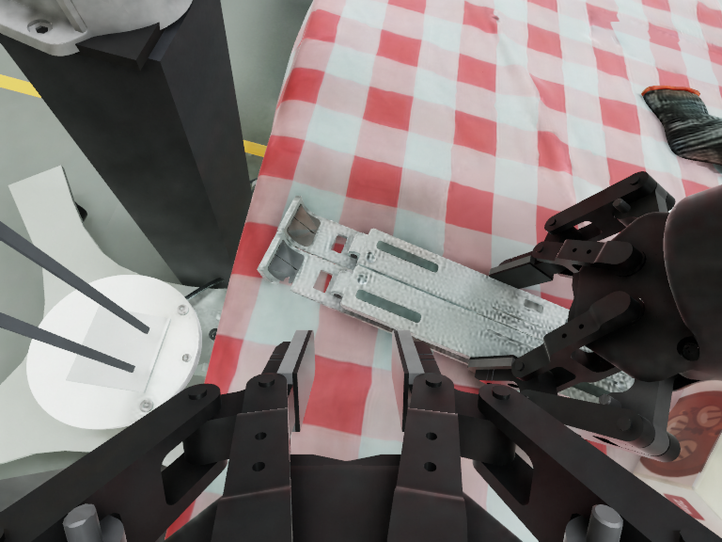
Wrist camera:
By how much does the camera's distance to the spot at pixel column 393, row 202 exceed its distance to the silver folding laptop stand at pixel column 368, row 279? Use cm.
approximately 4.2 cm
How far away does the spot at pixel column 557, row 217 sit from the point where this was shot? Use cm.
approximately 22.9 cm
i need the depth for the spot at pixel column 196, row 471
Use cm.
approximately 10.4 cm
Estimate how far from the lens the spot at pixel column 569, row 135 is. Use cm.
approximately 35.5 cm
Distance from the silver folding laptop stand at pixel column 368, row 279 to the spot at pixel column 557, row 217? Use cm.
approximately 12.4 cm
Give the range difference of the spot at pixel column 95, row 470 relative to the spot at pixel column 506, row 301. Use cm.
approximately -17.7 cm
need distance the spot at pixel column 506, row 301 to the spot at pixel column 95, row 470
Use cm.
approximately 23.8 cm
